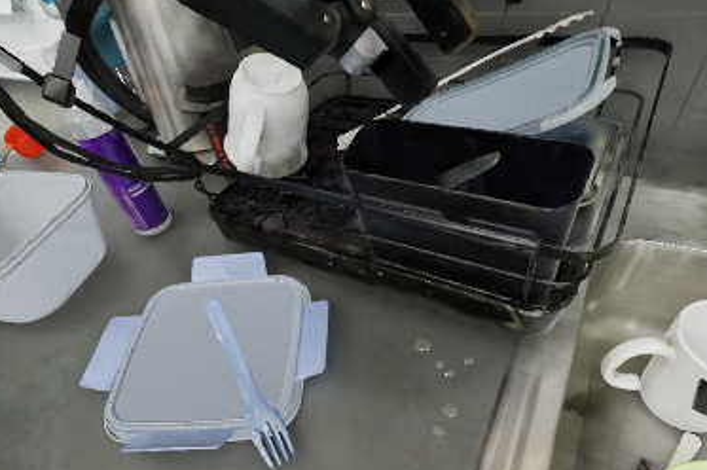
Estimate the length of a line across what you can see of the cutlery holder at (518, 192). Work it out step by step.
Actual size ≈ 16.0 cm
Edge pixels: (348, 144), (581, 197)
Size in pixels = sqrt((581 - 348)^2 + (197 - 144)^2) = 239 px
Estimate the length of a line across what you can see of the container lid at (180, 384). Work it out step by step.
Actual size ≈ 20.5 cm
Edge pixels: (110, 435), (308, 292)
Size in pixels = sqrt((308 - 110)^2 + (435 - 292)^2) = 244 px
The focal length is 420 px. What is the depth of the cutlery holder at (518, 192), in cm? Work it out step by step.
Distance = focal length * actual size / size in pixels = 420 * 16.0 / 239 = 28.1 cm
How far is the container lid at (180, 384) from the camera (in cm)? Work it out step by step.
Distance = focal length * actual size / size in pixels = 420 * 20.5 / 244 = 35.3 cm
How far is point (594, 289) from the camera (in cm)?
45.8
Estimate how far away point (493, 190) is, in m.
0.30
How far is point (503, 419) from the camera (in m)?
0.31
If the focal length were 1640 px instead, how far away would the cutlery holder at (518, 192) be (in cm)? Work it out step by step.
Distance = focal length * actual size / size in pixels = 1640 * 16.0 / 239 = 109.8 cm
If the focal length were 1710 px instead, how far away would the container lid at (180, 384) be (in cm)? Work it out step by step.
Distance = focal length * actual size / size in pixels = 1710 * 20.5 / 244 = 143.7 cm
